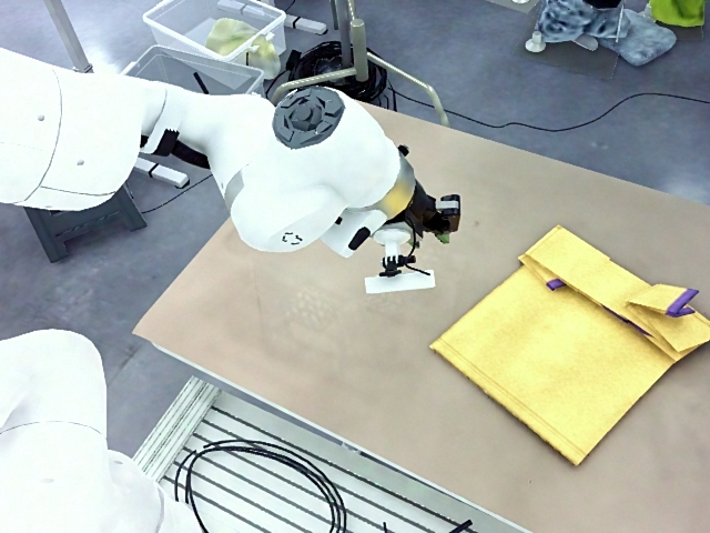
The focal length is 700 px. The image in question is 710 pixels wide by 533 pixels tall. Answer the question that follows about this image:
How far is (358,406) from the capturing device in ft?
3.082

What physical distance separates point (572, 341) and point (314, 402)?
36.4 centimetres

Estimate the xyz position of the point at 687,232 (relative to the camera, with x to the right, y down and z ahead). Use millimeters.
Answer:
(509, -52, 1078)

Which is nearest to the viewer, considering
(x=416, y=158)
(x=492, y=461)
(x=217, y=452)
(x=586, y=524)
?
(x=586, y=524)

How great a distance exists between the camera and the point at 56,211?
2.497 metres

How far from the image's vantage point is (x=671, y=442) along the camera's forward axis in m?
0.877

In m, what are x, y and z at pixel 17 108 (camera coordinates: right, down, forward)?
(-0.230, -0.108, 0.479)

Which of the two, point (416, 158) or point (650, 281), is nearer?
point (650, 281)

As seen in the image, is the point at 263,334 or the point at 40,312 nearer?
the point at 263,334

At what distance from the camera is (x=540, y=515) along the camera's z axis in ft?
2.736

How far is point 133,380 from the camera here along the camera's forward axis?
2045 mm

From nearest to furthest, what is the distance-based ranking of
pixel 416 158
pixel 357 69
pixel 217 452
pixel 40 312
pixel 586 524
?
pixel 586 524 < pixel 217 452 < pixel 416 158 < pixel 40 312 < pixel 357 69

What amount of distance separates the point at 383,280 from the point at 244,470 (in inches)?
16.32

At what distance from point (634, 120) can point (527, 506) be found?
2053mm

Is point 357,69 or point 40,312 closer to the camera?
point 40,312

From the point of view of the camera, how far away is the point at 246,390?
97.5 centimetres

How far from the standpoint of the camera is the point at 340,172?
67.1cm

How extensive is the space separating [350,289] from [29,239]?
5.794 ft

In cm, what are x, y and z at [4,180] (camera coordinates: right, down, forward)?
(-24.6, -6.0, 49.5)

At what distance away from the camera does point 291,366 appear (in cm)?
98.5

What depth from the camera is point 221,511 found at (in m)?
1.000

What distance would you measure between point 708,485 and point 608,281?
0.985ft

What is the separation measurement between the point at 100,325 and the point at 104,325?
14mm
